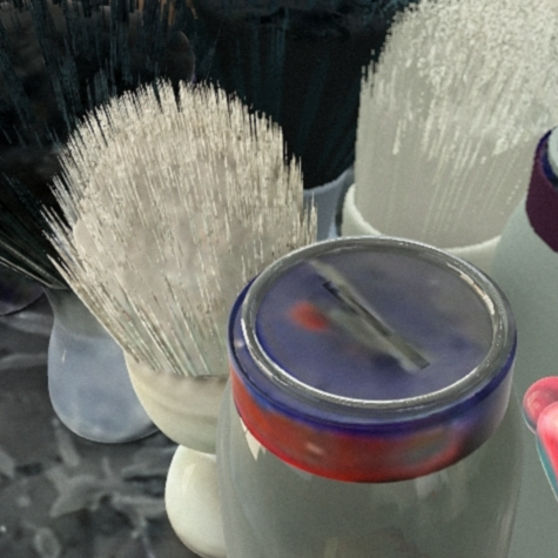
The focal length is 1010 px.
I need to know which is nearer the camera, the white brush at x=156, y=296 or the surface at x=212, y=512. the white brush at x=156, y=296
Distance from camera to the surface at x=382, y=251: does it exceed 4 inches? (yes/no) yes
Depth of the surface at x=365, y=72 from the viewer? approximately 10.9 inches
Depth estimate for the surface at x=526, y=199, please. approximately 9.7 inches
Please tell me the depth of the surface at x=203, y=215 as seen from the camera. approximately 9.7 inches
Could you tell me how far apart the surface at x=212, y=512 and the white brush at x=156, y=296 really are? approximately 4.2 inches
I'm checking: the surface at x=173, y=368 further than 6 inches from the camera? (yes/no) yes
